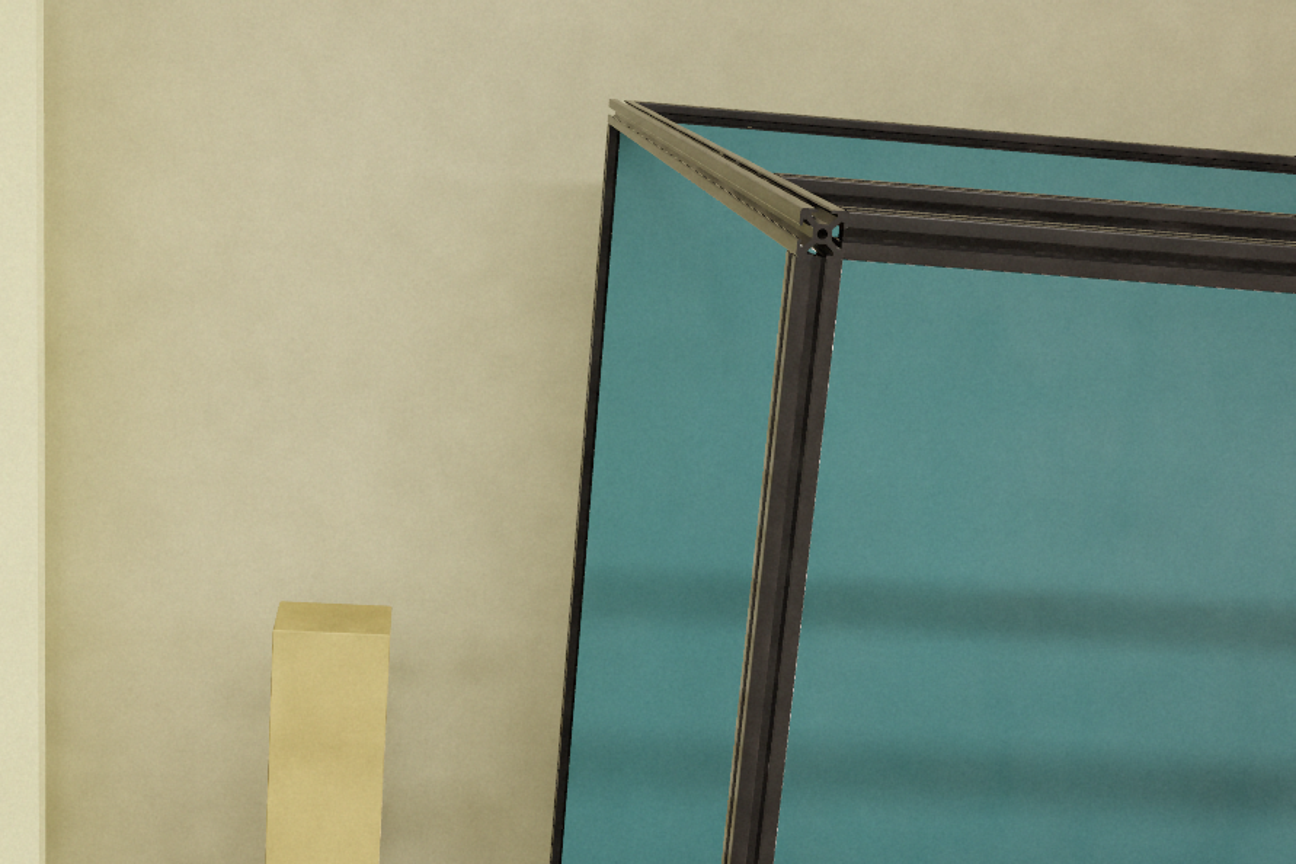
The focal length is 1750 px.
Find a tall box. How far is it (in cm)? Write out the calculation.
Location: (341, 845)
Edges: (267, 765), (383, 770)
Size in the image = sqrt((383 - 267)^2 + (770 - 765)^2) = 116 px
Real size ≈ 10.0 cm
Depth = focal length * real size / size in the image = 1750 * 10.0 / 116 = 150.9 cm
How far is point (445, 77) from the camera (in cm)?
160.9
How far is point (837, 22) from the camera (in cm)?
162.0
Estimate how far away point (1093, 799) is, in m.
1.61
